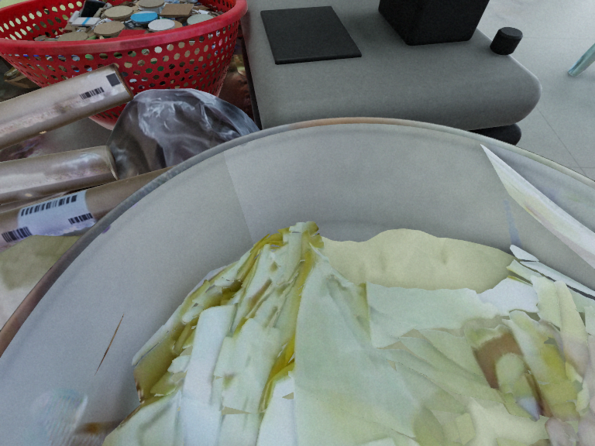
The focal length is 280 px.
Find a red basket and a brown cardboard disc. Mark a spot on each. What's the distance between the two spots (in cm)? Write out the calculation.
Red basket: at (57, 50), depth ≈ 38.0 cm
Brown cardboard disc: at (112, 11), depth ≈ 63.1 cm
Difference in the image plane ≈ 25.9 cm
Depth difference = 63.1 − 38.0 = 25.1 cm
Distance = √(difference in the image plane² + depth difference²) = √(25.9² + 25.1²) = 36.1 cm
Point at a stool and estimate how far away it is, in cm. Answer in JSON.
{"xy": [586, 64], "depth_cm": 77.0}
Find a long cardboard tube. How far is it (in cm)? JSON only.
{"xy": [63, 112], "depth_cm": 39.8}
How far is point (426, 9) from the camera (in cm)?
45.6
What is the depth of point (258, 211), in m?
0.398
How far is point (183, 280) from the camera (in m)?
0.363
